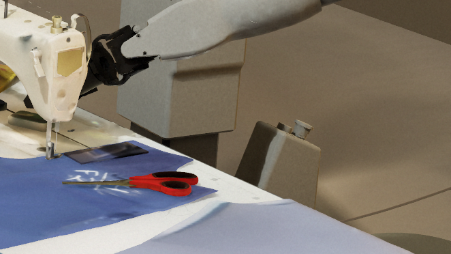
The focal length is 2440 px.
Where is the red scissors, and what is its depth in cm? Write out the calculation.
Location: (177, 185)
Edges: (62, 184), (196, 184)
Size in the image = 196 - 62 = 134 px
Physical size ≈ 21.5 cm
Distance = focal length · physical size / size in the image = 2440 · 21.5 / 134 = 391.5 cm
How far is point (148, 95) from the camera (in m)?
4.29
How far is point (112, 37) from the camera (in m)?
3.98
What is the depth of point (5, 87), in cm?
429.8
